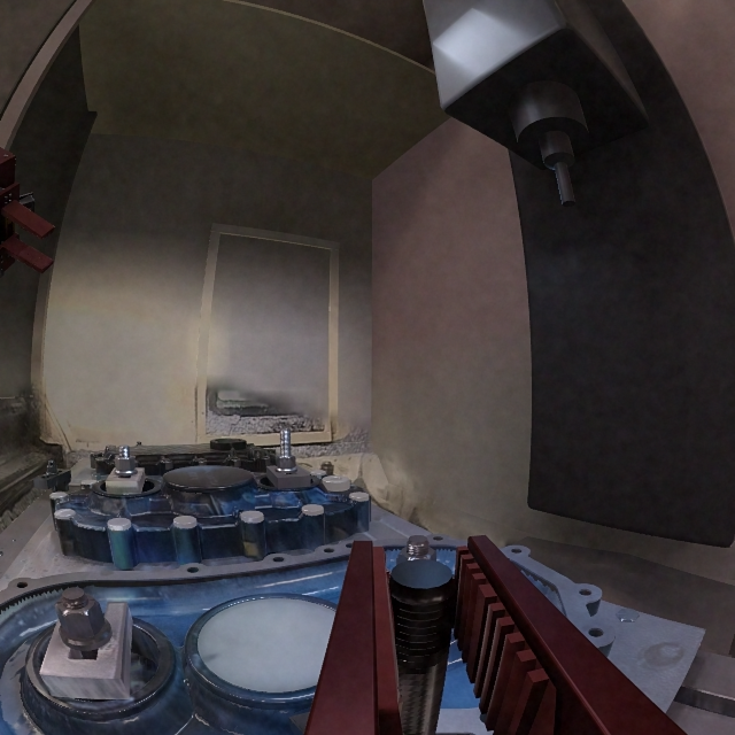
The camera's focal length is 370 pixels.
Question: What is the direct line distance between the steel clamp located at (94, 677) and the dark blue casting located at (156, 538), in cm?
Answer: Roughly 23.5 centimeters.

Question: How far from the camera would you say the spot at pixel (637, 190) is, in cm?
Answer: Depth: 56.1 centimeters.

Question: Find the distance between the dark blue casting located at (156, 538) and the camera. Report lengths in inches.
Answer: I'd estimate 11.9 inches.

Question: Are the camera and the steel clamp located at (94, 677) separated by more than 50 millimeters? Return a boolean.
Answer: True

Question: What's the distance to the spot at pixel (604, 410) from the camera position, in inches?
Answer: The depth is 25.8 inches.

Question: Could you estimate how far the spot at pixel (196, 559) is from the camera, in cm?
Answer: I'd say 31.2 centimeters.

